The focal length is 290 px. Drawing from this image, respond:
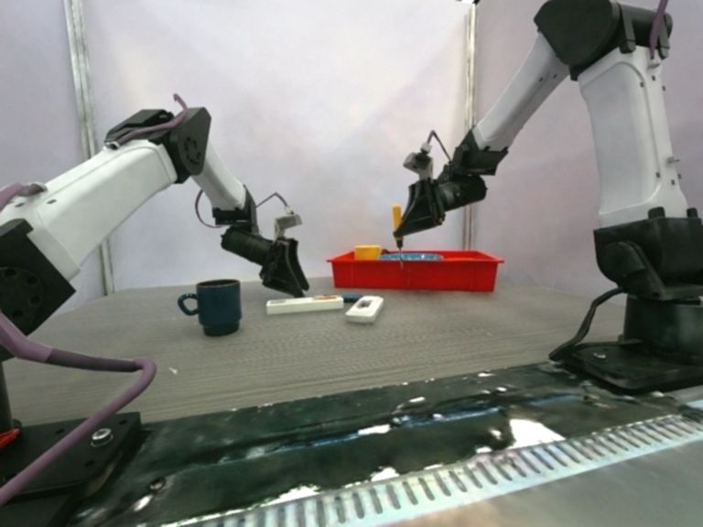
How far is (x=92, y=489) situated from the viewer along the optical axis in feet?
0.568

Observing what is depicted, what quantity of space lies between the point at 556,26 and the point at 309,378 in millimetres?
529

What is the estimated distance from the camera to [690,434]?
8.88 inches

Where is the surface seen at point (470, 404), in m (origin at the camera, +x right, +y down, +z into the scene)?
(0.108, 0.128, 0.263)

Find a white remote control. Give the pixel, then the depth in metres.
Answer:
(364, 315), 0.487 metres

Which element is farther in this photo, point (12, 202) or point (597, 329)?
point (597, 329)

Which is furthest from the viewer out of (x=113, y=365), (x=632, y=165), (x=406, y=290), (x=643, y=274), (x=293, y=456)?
(x=406, y=290)

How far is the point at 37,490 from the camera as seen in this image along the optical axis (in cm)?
16.4

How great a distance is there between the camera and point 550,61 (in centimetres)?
40.3

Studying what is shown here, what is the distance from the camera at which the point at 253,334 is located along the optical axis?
0.458 m

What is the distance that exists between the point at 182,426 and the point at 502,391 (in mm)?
291

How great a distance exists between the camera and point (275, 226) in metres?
0.606

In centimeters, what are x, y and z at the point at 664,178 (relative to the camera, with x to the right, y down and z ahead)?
(32.8, -8.9, 30.6)

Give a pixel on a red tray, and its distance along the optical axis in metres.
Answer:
[482, 271], 0.697 metres

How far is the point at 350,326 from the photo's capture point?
0.486 metres

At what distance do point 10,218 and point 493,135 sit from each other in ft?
2.028

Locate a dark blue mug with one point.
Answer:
(219, 299)

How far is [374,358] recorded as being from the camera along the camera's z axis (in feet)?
1.199

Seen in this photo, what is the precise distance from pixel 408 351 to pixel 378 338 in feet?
0.200

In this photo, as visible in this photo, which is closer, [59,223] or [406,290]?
[59,223]
